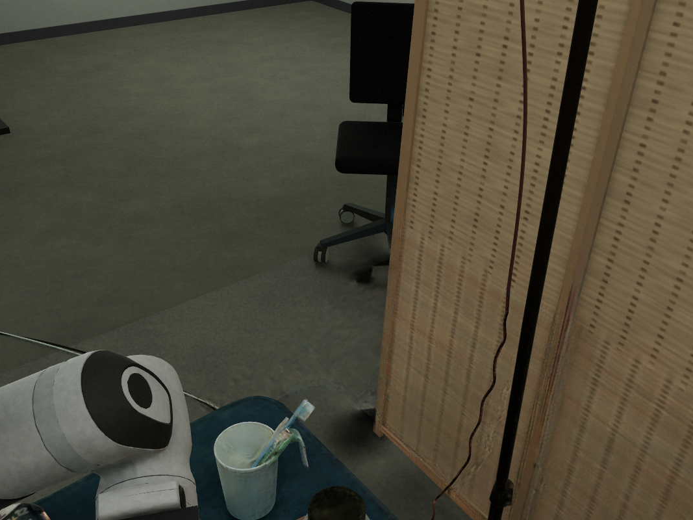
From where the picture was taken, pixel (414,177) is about 1.6 m away.
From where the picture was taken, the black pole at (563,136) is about 0.7 m away.
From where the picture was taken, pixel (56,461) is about 0.6 m away.
